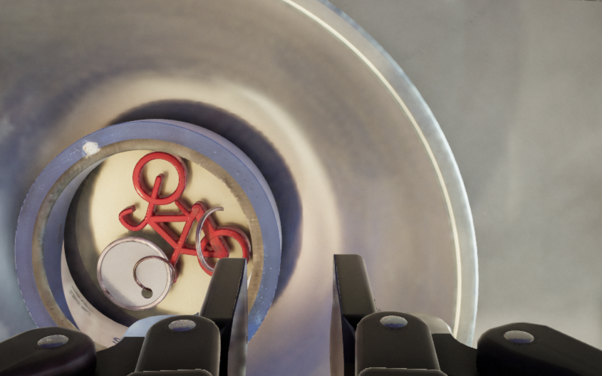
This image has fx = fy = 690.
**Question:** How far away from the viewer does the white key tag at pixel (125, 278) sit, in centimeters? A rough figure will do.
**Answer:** 27 centimeters

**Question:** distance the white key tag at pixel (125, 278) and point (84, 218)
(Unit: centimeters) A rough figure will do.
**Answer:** 3 centimeters

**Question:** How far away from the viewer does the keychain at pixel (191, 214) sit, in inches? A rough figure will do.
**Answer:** 10 inches

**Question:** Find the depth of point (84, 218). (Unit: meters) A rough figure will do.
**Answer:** 0.27 meters

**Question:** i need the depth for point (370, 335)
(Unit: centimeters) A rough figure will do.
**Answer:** 11 centimeters

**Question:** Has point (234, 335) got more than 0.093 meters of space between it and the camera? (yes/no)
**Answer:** yes

